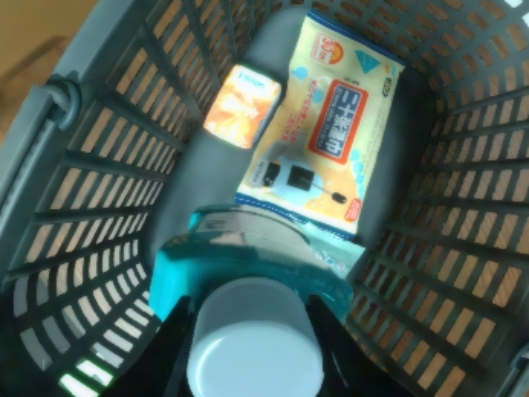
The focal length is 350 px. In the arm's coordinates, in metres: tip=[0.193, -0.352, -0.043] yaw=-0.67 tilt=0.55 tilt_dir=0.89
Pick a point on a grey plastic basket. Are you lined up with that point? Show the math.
Grey plastic basket: pixel (133, 8)
Going straight down, the gripper lands at: (251, 299)
Gap right in the picture ~ -0.050 m
Gap up in the picture ~ 0.118 m
Picture right, in the arm's axes = (cos(yaw), sin(yaw)) = (cos(-0.67), sin(-0.67)) = (0.784, -0.621)
Picture up, in the arm's axes = (-sin(yaw), cos(yaw)) = (0.621, 0.784)
Move = gap right * picture right + gap up * picture up = -0.050 * (0.784, -0.621) + 0.118 * (0.621, 0.784) = (0.034, 0.124) m
Goal = tip + move = (0.193, -0.352) + (0.034, 0.124) = (0.227, -0.228) m
Distance to move = sqrt(0.034**2 + 0.124**2) = 0.129 m
Lined up (within 0.02 m)? 0.129 >= 0.02, so no
